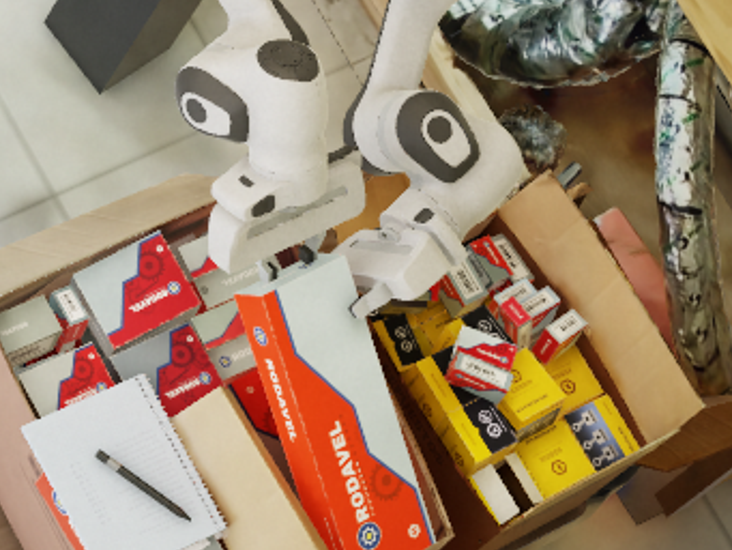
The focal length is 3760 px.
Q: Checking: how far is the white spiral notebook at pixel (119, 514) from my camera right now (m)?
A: 4.29 m.
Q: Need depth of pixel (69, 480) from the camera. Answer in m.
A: 4.29 m.
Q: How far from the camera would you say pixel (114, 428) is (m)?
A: 4.33 m.
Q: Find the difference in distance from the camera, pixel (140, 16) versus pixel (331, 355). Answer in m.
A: 1.10 m.
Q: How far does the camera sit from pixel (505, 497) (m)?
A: 4.51 m.
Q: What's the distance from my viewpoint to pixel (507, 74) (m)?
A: 5.62 m.
